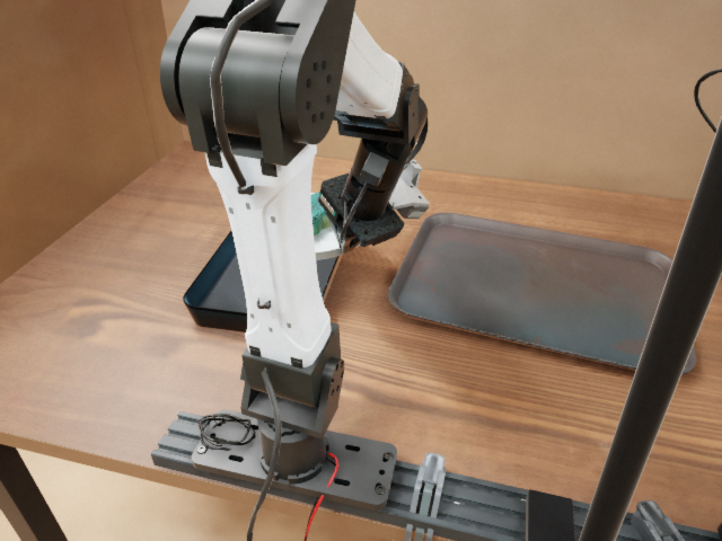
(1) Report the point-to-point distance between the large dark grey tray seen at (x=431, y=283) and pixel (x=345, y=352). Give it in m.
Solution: The actual distance between the large dark grey tray seen at (x=431, y=283) and pixel (x=345, y=352) is close to 0.196 meters.
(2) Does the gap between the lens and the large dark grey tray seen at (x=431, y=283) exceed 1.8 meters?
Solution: no
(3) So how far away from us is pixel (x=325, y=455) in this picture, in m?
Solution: Pixel (x=325, y=455) is at a depth of 0.554 meters.
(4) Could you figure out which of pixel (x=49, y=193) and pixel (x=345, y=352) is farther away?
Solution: Comparing pixel (x=345, y=352) and pixel (x=49, y=193), the more distant object is pixel (x=49, y=193).
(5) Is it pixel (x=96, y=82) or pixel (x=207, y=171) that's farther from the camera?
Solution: In terms of distance to the camera, between pixel (x=96, y=82) and pixel (x=207, y=171) the larger belongs to pixel (x=207, y=171).
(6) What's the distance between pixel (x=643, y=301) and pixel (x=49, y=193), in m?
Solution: In the real scene, pixel (x=643, y=301) and pixel (x=49, y=193) are separated by 0.948 meters, point to point.
